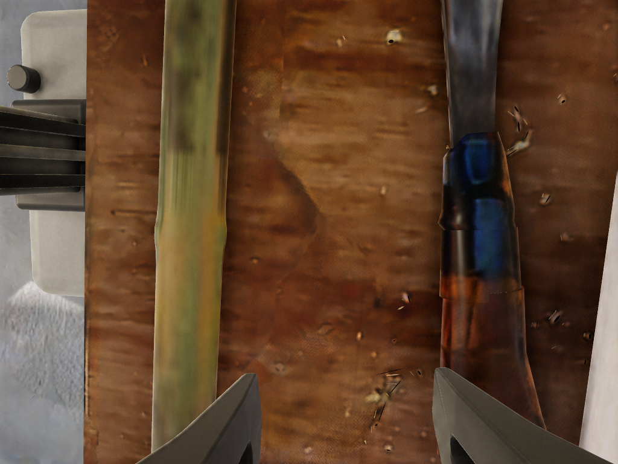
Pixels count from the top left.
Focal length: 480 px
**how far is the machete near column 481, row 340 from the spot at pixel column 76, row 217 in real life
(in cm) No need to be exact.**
Roughly 76 cm.

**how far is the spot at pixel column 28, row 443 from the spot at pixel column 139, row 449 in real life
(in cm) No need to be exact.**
Roughly 109 cm.

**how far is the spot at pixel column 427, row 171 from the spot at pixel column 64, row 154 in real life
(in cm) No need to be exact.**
Roughly 57 cm.

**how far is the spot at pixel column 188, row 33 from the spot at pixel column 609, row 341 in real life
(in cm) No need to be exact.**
Roughly 18 cm.

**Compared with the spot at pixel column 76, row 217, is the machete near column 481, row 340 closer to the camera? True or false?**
True.

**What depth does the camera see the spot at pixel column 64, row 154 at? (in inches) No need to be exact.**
Roughly 24 in.

